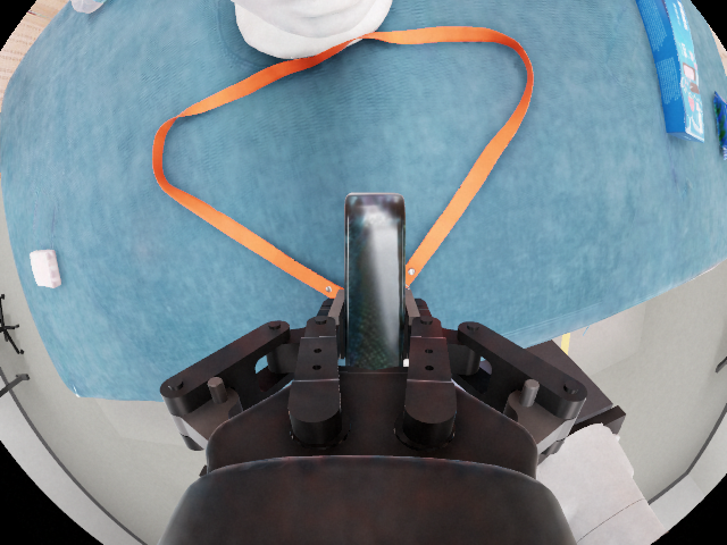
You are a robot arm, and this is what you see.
Operator: How much extra distance from the camera does the white tissue pack at column 39, row 260 have compared with the surface at column 361, row 277?
Robot: 12.5 centimetres
Operator: From the camera, how far is the surface at column 483, row 154?
Robot: 21.7 centimetres
Operator: How far is the orange lanyard at column 210, row 212 from me, looking through this camera?
Robot: 24.2 centimetres
Operator: i need the depth for the surface at column 248, row 3
Robot: 8.3 centimetres
Operator: Taking depth into account, what's the distance between the orange lanyard at column 210, row 212 and the white tissue pack at column 39, row 260?
Robot: 35.8 centimetres
Operator: Which is at a greater distance from the camera, the surface at column 299, row 14 or the surface at column 52, row 283?
Robot: the surface at column 52, row 283
